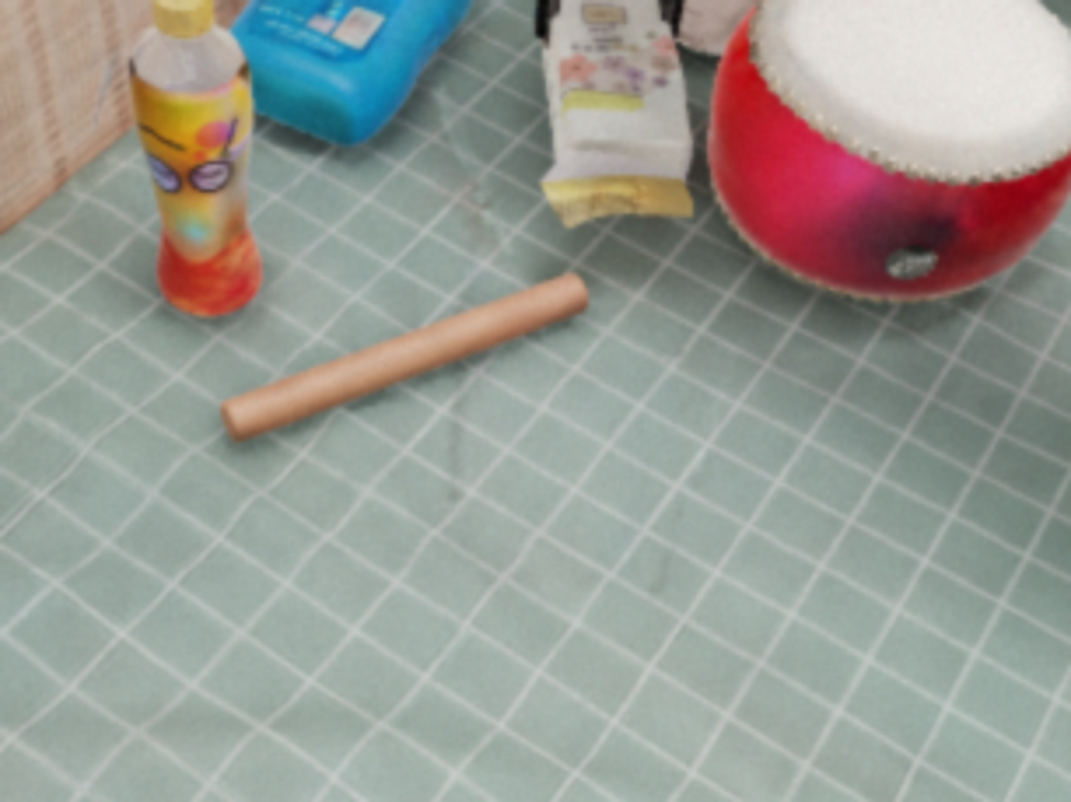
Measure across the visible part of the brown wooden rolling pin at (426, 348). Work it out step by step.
Real span ≈ 24.5 cm
Edge pixels: (224, 424), (587, 288)
Apparent span = √((587 - 224)² + (424 - 288)²) = 388 px
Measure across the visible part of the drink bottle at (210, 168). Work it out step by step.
Real span ≈ 5.4 cm
Edge pixels: (150, 172), (248, 166)
Apparent span = √((248 - 150)² + (172 - 166)²) = 98 px
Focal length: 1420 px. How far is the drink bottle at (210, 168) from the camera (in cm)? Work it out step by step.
Depth = focal length · real span / apparent span = 1420 · 5.4 / 98 = 78.2 cm
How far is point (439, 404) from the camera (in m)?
0.86
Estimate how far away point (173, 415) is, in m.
0.84
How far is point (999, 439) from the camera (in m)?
0.87
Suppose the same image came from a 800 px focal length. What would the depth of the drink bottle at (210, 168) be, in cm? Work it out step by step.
Depth = focal length · real span / apparent span = 800 · 5.4 / 98 = 44.1 cm
